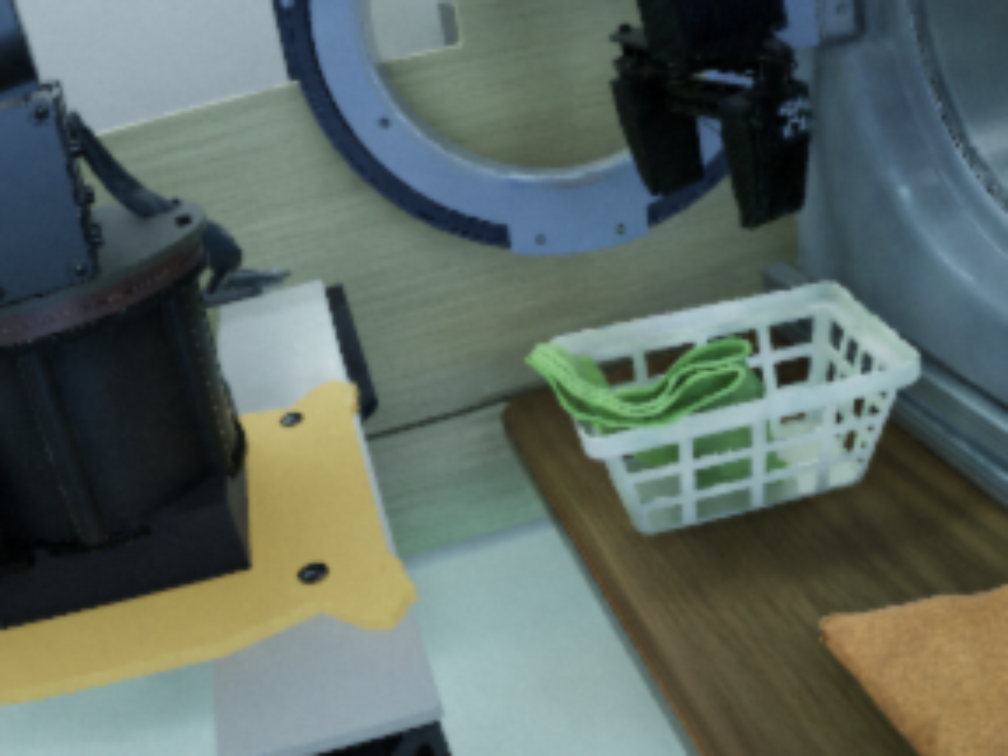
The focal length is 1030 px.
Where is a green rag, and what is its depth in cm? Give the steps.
Pixel: (568, 372)
Opposite edges: (553, 390), (762, 386)
Apparent size = √((762 - 553)² + (390 - 386)²) = 209 px
True size ≈ 8.2 cm
Depth = focal length × true size / apparent size = 1030 × 8.2 / 209 = 40.4 cm
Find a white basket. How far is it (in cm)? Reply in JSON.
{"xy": [645, 505], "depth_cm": 42.2}
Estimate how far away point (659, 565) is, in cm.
41.4
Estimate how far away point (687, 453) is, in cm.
40.8
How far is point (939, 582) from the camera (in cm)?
37.0
